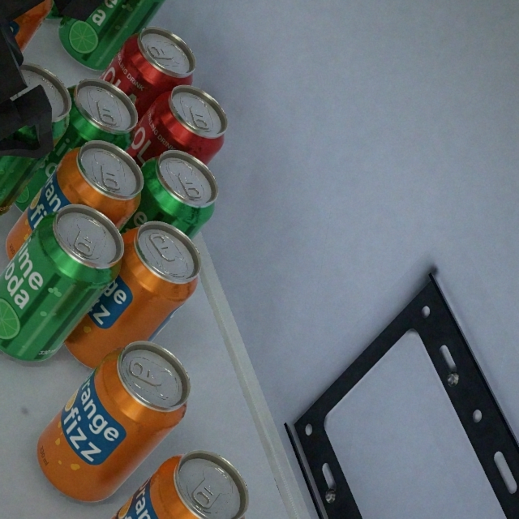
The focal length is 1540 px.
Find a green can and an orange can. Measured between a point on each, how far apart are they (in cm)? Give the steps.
Green can: pixel (69, 238), depth ≈ 105.6 cm
Orange can: pixel (68, 448), depth ≈ 102.8 cm
Difference in the image plane ≈ 14.1 cm
Depth difference = 105.6 − 102.8 = 2.8 cm
Total distance = √(difference in the image plane² + depth difference²) = √(14.1² + 2.8²) = 14.4 cm
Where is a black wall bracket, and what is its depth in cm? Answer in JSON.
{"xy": [444, 328], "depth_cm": 112.9}
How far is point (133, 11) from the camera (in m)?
1.342
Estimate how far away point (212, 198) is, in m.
1.179
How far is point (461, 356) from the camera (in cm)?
111.3
